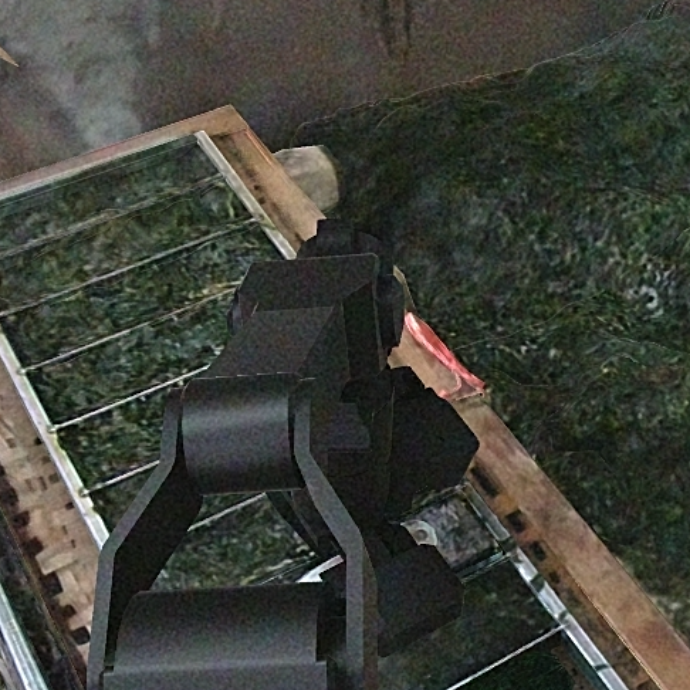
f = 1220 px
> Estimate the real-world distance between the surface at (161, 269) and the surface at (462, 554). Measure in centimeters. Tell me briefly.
Around 35.9 cm.
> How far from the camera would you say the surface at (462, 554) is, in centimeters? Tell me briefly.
80.6 cm from the camera.
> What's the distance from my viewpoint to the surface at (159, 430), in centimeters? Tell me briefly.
Depth: 89.4 cm.
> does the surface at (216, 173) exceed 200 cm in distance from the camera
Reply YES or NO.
NO.
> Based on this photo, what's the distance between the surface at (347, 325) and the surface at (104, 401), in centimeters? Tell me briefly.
Straight line: 41.5 cm.
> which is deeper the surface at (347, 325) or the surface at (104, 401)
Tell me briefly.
That's the surface at (104, 401).
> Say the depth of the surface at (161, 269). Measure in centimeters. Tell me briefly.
100.1 cm from the camera.
